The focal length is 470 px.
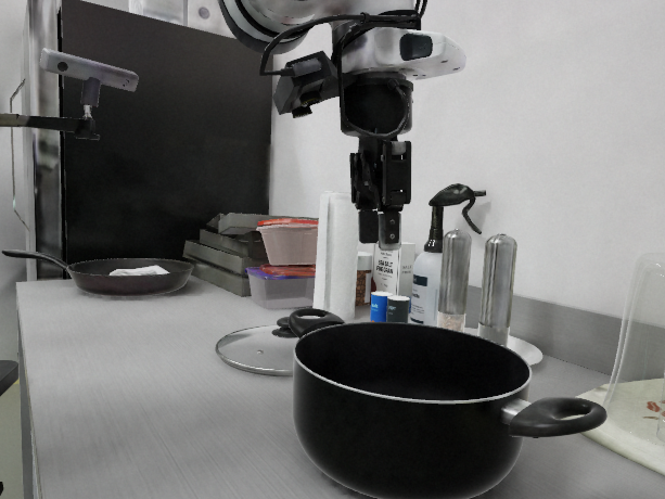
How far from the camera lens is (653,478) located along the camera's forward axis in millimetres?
463

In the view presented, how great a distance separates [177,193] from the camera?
4.984 ft

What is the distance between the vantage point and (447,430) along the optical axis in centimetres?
37.7

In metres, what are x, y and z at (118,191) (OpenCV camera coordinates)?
(-0.643, -0.175, 1.420)

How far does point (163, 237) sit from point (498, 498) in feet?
4.319

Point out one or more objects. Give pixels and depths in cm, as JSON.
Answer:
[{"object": "black pot", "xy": [437, 408], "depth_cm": 37.4}, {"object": "frying pan", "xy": [89, 281], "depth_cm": 111.8}, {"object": "red lidded food container", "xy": [301, 238], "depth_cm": 110.0}]

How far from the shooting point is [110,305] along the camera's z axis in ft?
3.492

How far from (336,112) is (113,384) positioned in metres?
0.999

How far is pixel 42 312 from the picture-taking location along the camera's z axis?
3.204ft

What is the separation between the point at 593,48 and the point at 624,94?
10.1cm

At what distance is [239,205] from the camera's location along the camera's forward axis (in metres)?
1.644

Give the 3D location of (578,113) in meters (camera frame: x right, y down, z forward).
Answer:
(0.422, -0.233, 0.801)

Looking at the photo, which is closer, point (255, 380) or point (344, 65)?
point (344, 65)

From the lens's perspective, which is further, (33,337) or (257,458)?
(33,337)

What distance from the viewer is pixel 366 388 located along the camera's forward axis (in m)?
0.608

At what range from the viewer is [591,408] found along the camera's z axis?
14.47 inches

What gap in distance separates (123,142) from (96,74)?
20.65 inches
